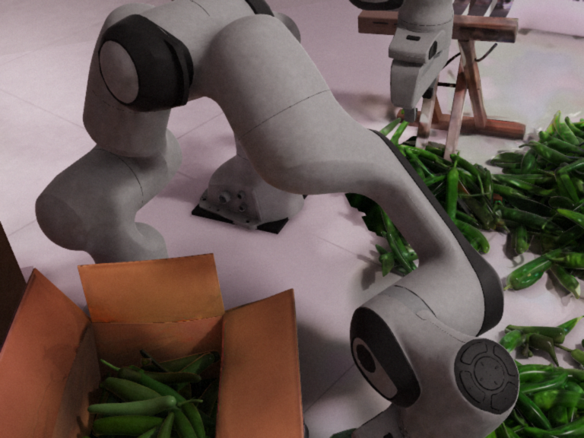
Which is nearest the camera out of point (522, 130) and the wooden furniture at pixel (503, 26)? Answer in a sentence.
The wooden furniture at pixel (503, 26) is closer.
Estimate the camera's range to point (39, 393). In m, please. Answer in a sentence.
Point (39, 393) sits about 0.818m away.
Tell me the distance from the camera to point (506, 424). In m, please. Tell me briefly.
Maybe 1.116m.
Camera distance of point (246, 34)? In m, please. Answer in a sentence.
It's 0.768m away.
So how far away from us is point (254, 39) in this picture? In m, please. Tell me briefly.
0.767m or so.
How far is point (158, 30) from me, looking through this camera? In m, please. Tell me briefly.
Maybe 0.795m.
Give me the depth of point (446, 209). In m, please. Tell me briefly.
1.489m, roughly.
